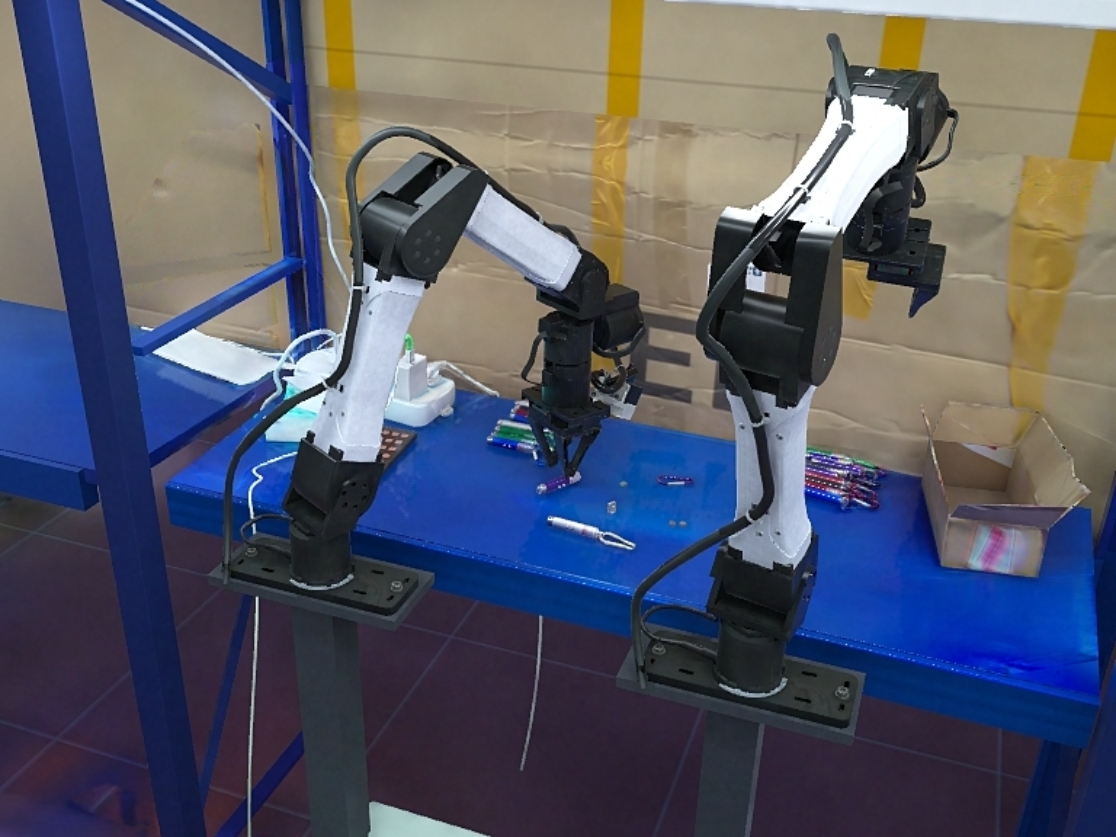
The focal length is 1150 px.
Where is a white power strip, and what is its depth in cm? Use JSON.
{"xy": [420, 410], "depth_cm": 156.9}
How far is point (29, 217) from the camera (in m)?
1.881
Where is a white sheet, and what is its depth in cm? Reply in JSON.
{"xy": [239, 368], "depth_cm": 169.1}
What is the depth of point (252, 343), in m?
1.830
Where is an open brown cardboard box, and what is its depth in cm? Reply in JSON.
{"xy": [969, 457], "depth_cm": 144.1}
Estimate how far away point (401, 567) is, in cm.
125.3
